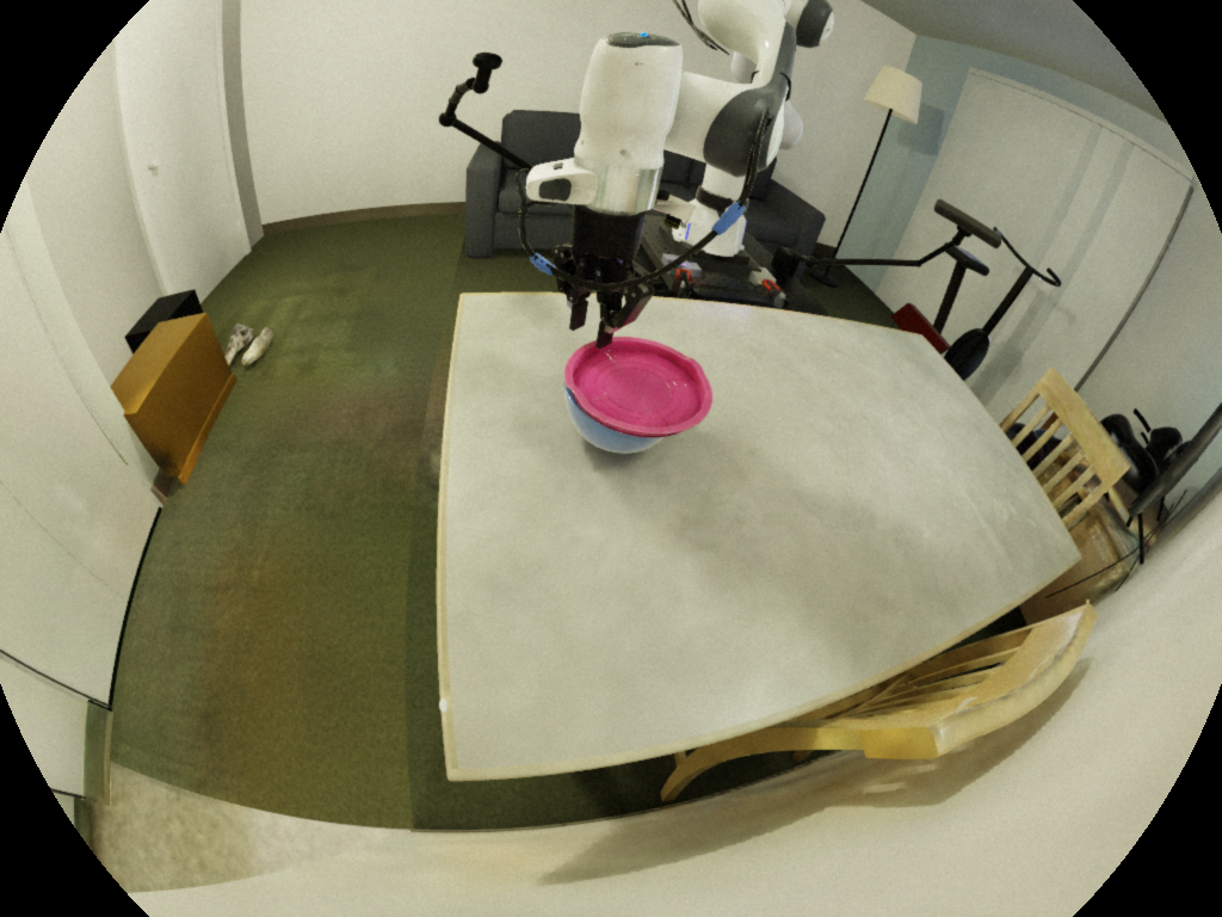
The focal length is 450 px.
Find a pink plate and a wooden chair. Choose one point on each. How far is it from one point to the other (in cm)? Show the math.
Pink plate: at (617, 382), depth ~ 53.1 cm
Wooden chair: at (1022, 688), depth ~ 25.4 cm
Gap in the image plane ~ 48.7 cm
Depth gap = 53.1 - 25.4 = 27.7 cm
Total distance = sqrt(gap in the image plane**2 + depth gap**2) = sqrt(48.7**2 + 27.7**2) = 56.0 cm
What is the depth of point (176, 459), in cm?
110.1
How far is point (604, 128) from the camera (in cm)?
31.8
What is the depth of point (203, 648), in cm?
84.0
